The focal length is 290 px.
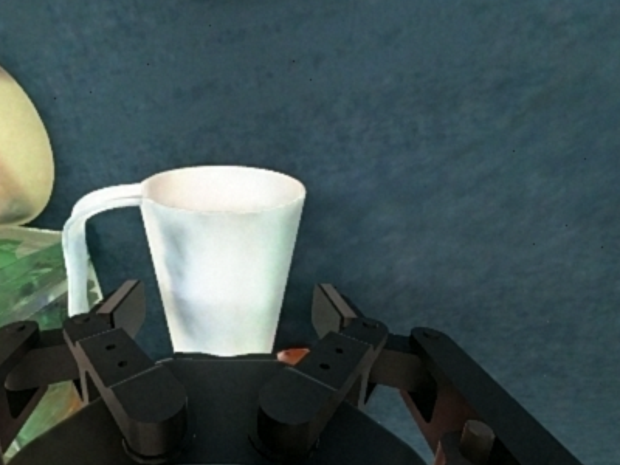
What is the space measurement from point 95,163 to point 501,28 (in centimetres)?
22.6

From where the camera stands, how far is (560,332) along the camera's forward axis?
0.737ft

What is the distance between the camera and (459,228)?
0.646 feet

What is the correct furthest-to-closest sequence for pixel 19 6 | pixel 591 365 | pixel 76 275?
pixel 591 365 → pixel 19 6 → pixel 76 275

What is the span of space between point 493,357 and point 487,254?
0.078 metres

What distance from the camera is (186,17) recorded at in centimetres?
14.8

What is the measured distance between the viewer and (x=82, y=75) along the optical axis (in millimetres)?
149

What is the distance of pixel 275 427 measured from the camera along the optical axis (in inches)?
2.06

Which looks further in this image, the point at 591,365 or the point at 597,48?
the point at 591,365

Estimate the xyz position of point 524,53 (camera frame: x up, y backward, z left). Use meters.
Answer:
(0.080, -0.169, -0.090)

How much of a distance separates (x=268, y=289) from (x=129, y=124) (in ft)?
0.433

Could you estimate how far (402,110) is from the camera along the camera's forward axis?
17.3 centimetres

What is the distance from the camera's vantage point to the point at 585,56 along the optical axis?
172mm

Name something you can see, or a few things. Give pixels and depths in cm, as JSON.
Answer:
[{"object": "white cup", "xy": [247, 233], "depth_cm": 11.1}]

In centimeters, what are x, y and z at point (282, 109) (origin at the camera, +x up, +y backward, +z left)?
(6.7, -16.7, 2.0)

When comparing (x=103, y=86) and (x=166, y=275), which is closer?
(x=166, y=275)

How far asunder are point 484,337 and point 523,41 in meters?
0.166

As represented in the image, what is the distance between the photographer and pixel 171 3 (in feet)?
0.475
